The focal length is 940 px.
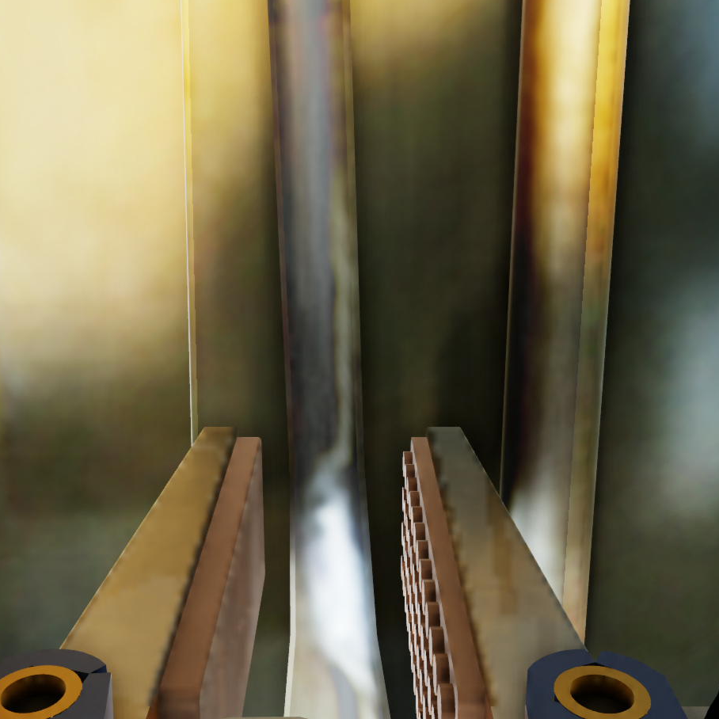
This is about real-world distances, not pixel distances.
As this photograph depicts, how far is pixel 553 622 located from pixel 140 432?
0.115 meters

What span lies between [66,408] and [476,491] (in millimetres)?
100

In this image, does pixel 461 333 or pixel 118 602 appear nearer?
pixel 118 602

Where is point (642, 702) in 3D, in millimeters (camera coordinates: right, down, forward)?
(18, 22, 59)

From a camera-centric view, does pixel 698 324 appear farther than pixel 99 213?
No

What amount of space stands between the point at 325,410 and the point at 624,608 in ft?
0.199

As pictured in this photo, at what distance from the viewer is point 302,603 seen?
123 mm

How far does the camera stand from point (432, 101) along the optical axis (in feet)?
0.416

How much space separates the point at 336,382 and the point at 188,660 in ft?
0.162

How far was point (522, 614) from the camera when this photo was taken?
7.8 cm

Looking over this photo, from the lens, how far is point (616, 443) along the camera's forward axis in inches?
5.43

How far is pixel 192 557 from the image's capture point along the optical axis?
8.7 cm

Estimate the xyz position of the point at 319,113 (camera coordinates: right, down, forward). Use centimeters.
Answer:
(-0.5, -2.9, 11.0)

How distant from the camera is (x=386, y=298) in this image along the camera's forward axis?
0.133 m

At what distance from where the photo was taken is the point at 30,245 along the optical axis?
0.169 meters

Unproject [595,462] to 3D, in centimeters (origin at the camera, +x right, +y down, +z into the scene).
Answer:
(3.2, 1.4, 12.8)

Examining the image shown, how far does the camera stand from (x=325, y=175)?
11.2 centimetres

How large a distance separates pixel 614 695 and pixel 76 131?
137 millimetres

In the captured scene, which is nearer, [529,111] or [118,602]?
[118,602]

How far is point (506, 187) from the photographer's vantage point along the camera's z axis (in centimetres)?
12.9

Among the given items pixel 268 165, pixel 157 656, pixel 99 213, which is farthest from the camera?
pixel 99 213

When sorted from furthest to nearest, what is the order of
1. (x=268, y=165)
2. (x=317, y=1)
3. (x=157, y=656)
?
1. (x=268, y=165)
2. (x=317, y=1)
3. (x=157, y=656)

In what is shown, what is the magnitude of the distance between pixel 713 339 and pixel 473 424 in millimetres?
36
